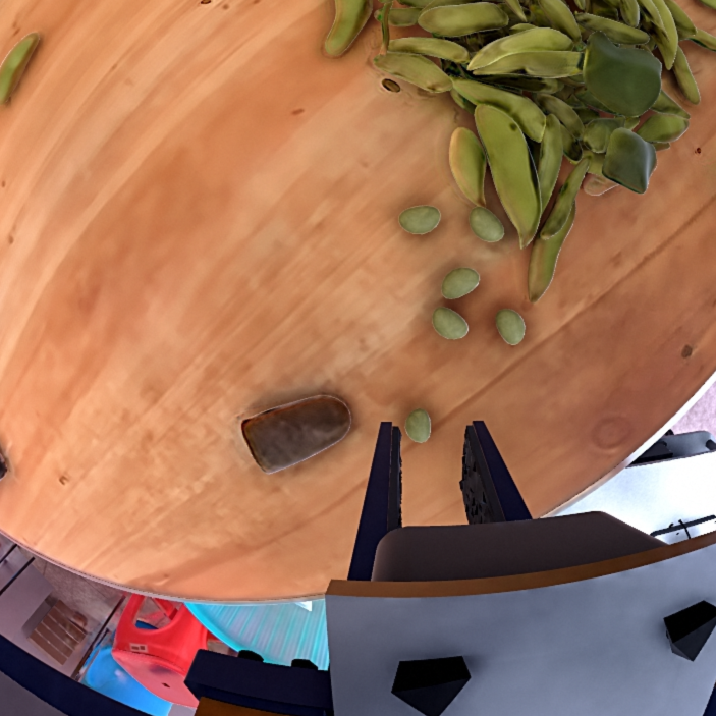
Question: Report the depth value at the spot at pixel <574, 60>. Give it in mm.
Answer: 81mm.

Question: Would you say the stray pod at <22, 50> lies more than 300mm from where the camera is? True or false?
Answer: False.

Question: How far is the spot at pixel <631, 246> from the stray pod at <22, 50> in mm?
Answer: 304mm.

